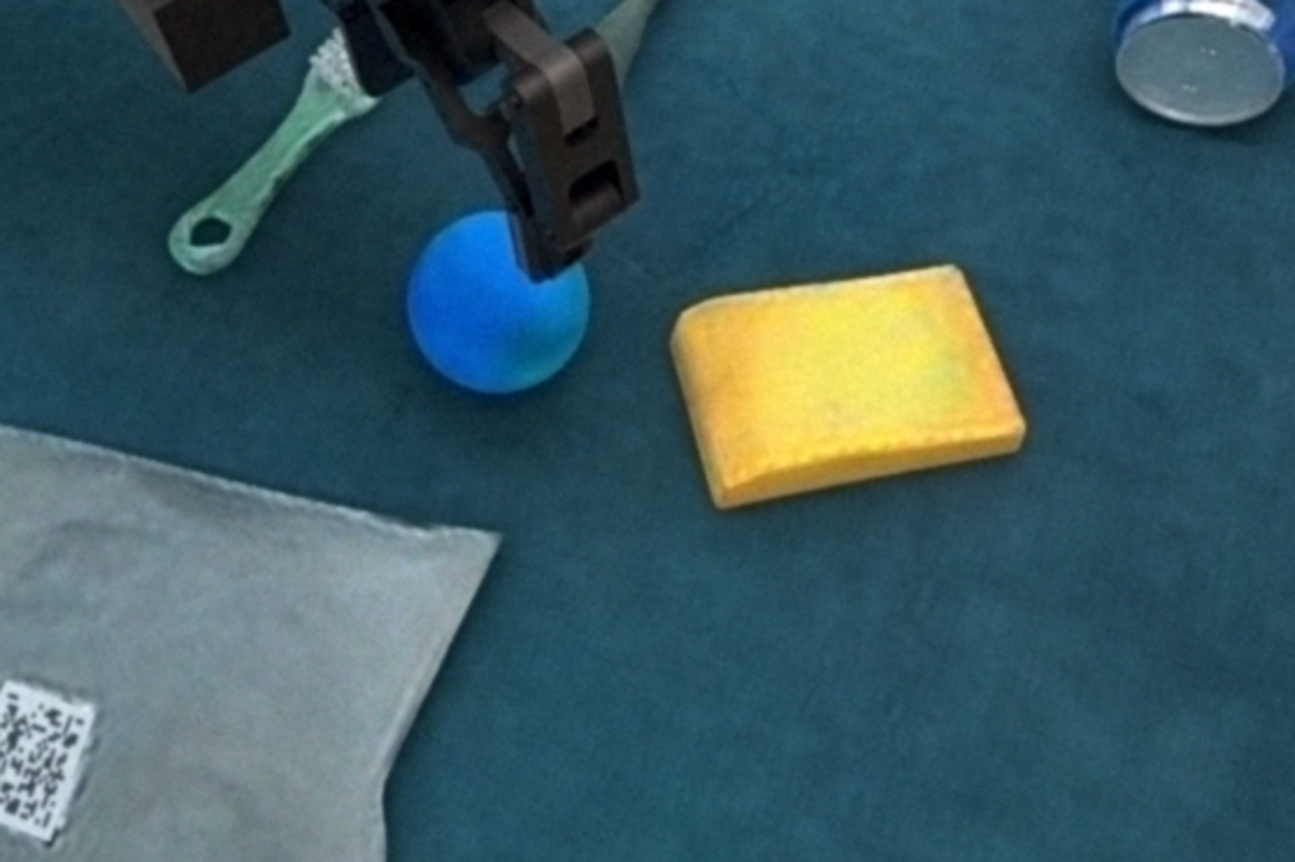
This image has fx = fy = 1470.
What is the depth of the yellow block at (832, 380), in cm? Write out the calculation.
Actual span ~ 10.4 cm
Endpoints: (688, 409), (992, 350)
Span in pixels = sqrt((992 - 688)**2 + (409 - 350)**2) = 310 px
Depth = focal length * actual span / span in pixels = 1470 * 10.4 / 310 = 49.3 cm
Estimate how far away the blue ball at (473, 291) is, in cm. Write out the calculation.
Actual span ~ 6.2 cm
Endpoints: (421, 254), (567, 360)
Span in pixels = sqrt((567 - 421)**2 + (360 - 254)**2) = 180 px
Depth = focal length * actual span / span in pixels = 1470 * 6.2 / 180 = 50.6 cm
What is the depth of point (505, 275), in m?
0.492
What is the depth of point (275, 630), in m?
0.473
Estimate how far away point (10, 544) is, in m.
0.504
